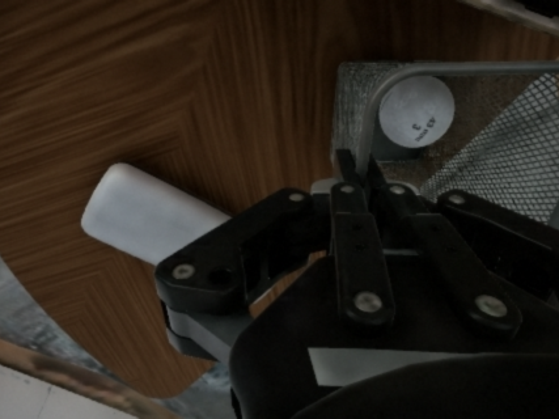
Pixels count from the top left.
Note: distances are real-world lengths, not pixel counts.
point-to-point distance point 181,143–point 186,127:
13 mm
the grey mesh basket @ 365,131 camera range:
134 mm
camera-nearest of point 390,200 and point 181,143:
point 390,200
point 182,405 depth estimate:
1316 mm
